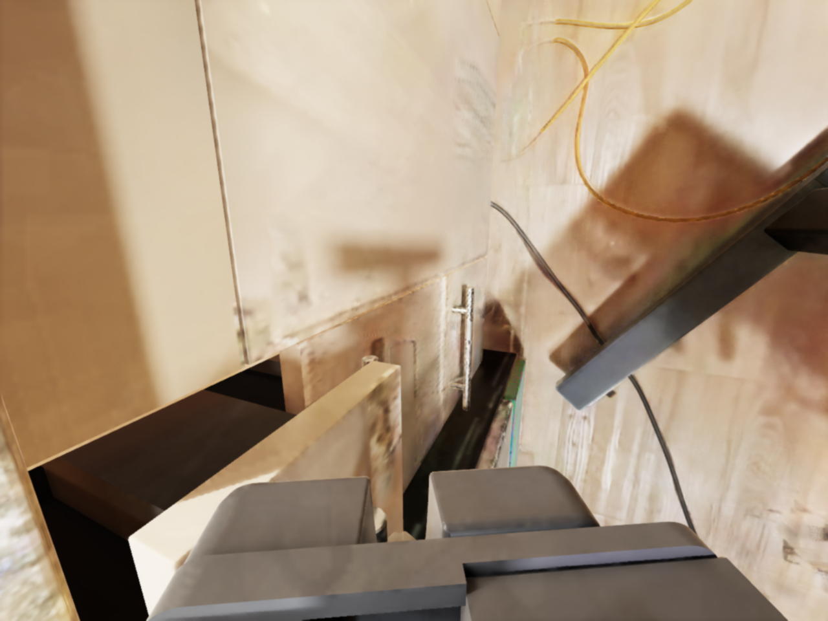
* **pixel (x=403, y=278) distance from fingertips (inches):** 9.4
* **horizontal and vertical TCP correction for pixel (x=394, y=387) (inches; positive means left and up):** (+0.0, +1.6)
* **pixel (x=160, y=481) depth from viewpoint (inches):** 5.6
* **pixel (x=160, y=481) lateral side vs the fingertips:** left
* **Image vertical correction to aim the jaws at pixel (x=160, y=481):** up
